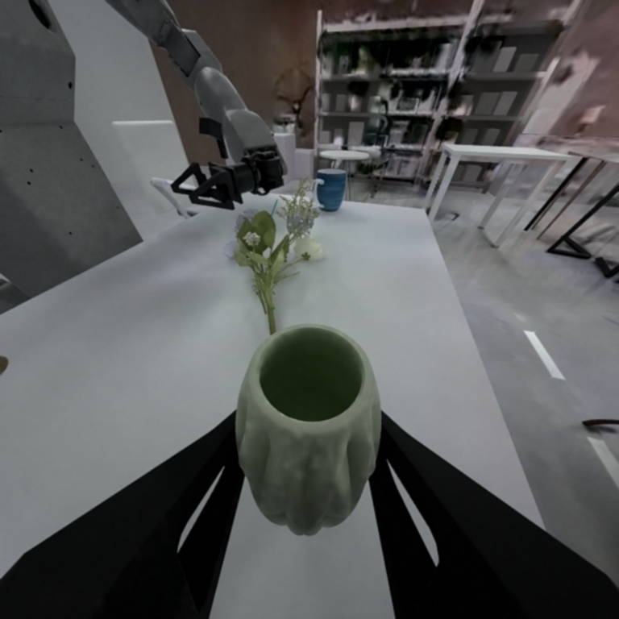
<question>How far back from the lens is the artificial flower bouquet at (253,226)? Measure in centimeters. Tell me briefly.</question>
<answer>Maybe 29.4 cm.</answer>
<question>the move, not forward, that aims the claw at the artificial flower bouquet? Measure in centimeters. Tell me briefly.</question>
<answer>That's 8.5 cm left and 10.1 cm up.</answer>
